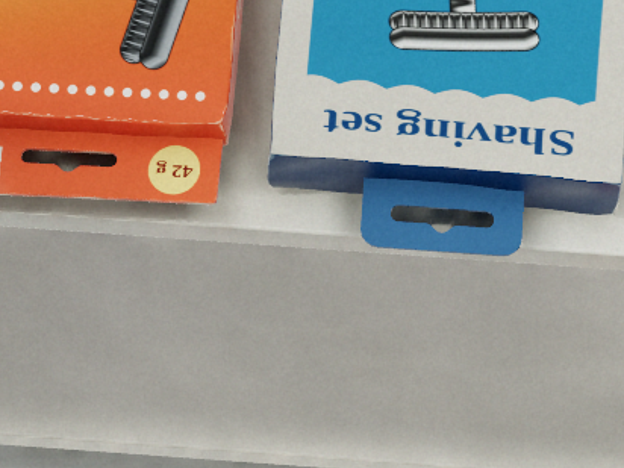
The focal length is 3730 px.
> How far off is the surface at column 56, row 405 from whoever took this picture?
around 1.49 m
> Is the surface at column 464, row 403 farther from the camera than the surface at column 205, row 81?
yes
> Judge whether the surface at column 84, row 385 lies more than 0.9 m away from the camera.
yes
> Which is closer to the camera if you compare the surface at column 350, row 414 and the surface at column 223, row 14?
the surface at column 223, row 14
> Give the depth of the surface at column 12, row 290 relative to the camera.
around 1.50 m
> how far away is the surface at column 56, row 405 from the surface at column 12, row 290
around 0.05 m
